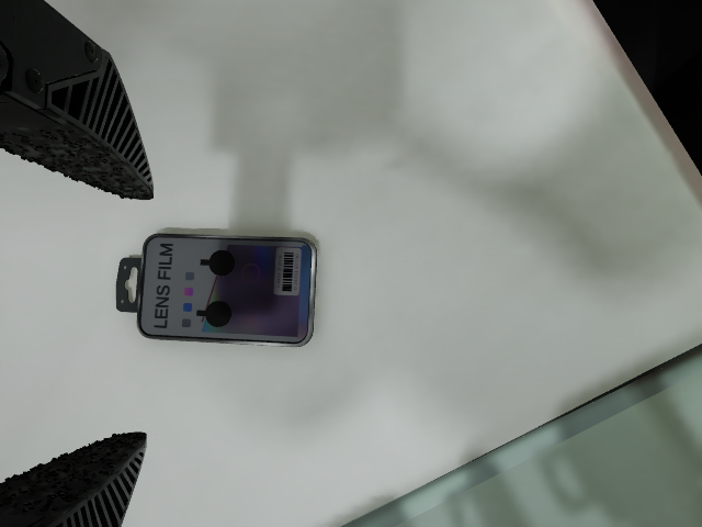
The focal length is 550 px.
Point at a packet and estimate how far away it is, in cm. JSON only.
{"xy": [250, 271], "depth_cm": 27.8}
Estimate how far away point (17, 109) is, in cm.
11.8
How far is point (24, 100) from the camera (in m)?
0.114
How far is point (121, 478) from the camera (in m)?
0.155
